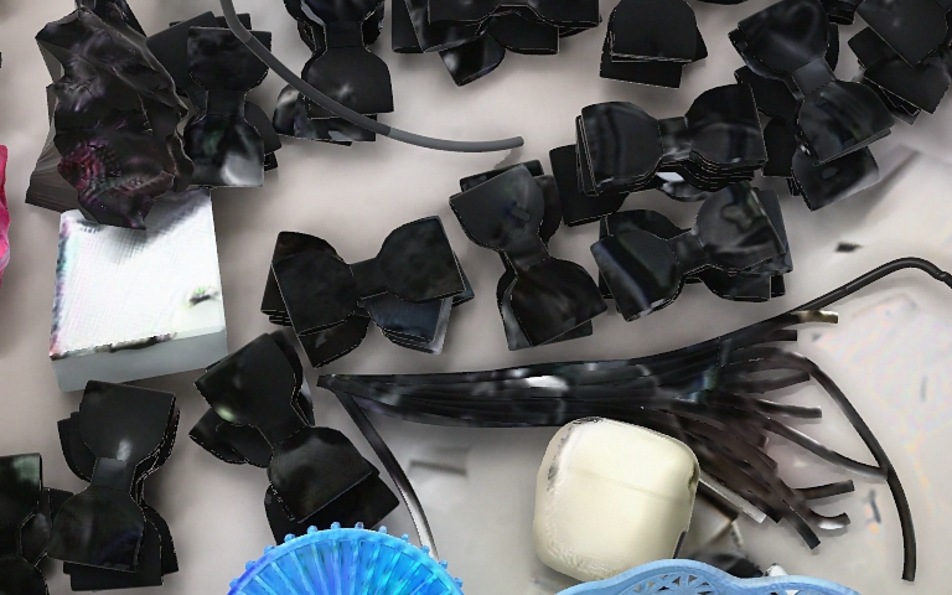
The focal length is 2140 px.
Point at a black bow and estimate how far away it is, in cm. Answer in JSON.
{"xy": [733, 223], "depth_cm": 78.8}
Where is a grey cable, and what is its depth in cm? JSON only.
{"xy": [438, 144], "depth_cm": 80.0}
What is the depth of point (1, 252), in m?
0.774
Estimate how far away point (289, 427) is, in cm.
75.9
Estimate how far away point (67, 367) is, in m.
0.772
